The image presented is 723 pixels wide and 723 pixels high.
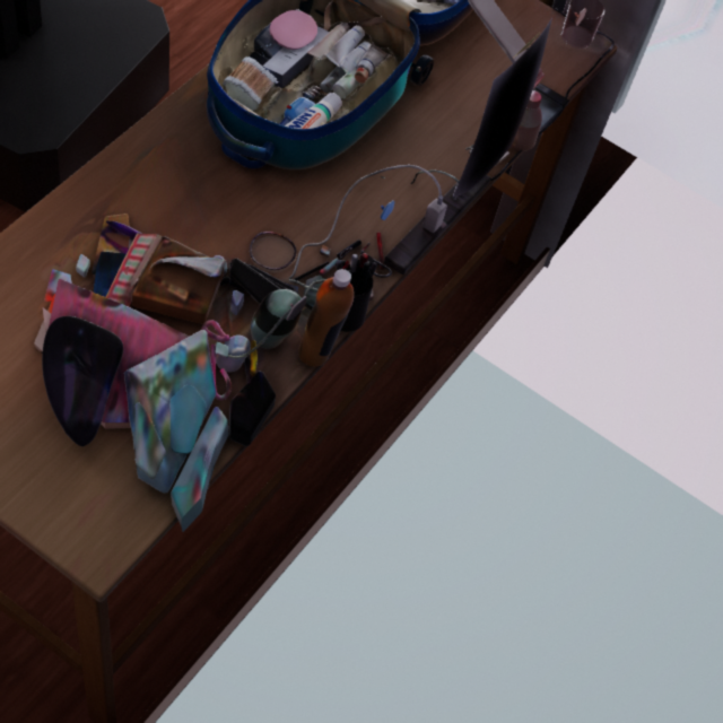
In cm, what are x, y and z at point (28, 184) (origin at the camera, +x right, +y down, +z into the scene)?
(-78.9, -41.9, 312.7)

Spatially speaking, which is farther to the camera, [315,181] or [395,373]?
[395,373]

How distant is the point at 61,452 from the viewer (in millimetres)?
2080

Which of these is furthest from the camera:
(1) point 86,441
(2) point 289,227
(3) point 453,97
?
(3) point 453,97

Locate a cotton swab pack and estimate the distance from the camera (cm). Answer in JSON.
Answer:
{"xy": [243, 87], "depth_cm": 245.6}

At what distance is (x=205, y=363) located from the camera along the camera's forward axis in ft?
7.020

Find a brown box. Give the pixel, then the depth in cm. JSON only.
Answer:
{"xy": [175, 276], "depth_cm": 223.0}

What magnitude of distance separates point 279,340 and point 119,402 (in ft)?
0.947

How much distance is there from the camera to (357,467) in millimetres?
2899

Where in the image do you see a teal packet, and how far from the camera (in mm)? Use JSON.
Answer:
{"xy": [186, 511], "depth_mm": 1999}

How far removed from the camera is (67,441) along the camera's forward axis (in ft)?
6.865

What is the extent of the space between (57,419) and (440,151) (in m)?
0.915

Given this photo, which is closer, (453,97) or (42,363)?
(42,363)

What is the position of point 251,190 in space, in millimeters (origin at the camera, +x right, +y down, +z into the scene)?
(-203, -315, 2426)

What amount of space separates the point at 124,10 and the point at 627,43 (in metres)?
1.309

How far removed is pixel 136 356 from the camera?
7.032ft

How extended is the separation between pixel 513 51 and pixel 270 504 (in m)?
1.142

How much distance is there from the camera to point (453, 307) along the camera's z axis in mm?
3275

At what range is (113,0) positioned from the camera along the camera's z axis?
3.350m

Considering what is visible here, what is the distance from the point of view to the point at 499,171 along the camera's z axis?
8.312ft
